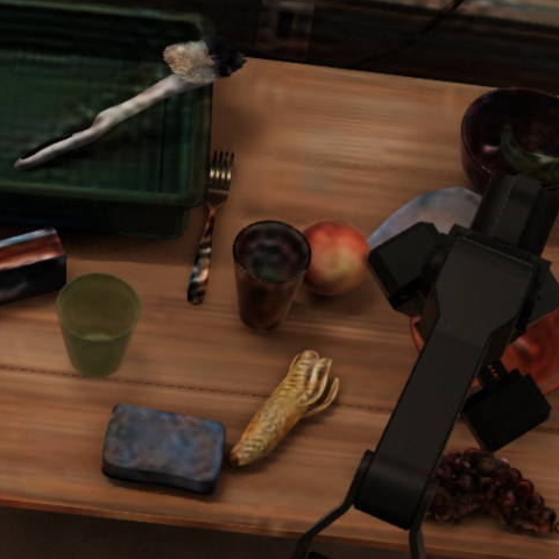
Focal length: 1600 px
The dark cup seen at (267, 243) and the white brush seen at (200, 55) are 23 centimeters apart.
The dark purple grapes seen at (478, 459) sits 151 centimeters from the camera.
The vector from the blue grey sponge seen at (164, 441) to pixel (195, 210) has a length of 30 centimeters.
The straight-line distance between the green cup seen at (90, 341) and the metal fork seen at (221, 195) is 29 centimeters.
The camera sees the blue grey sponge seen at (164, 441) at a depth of 147 centimeters.
